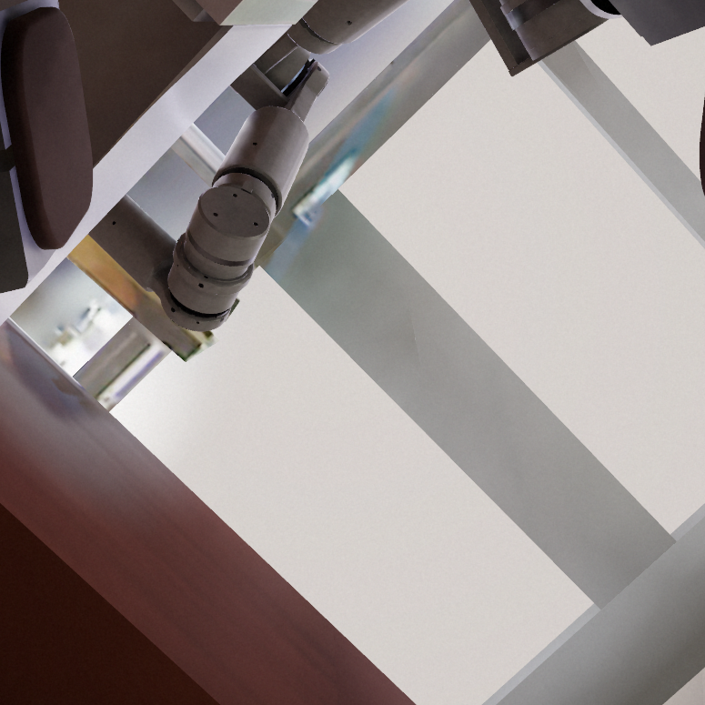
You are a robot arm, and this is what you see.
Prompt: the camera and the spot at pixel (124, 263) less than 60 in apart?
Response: yes

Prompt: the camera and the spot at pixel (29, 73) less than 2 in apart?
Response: no

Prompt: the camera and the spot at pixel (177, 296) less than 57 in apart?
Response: yes

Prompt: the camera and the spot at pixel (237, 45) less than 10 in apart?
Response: no

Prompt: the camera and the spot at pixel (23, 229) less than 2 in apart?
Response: no

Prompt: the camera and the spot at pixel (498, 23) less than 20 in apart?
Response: no

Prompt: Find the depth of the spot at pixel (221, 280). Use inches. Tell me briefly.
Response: About 32.4 in.

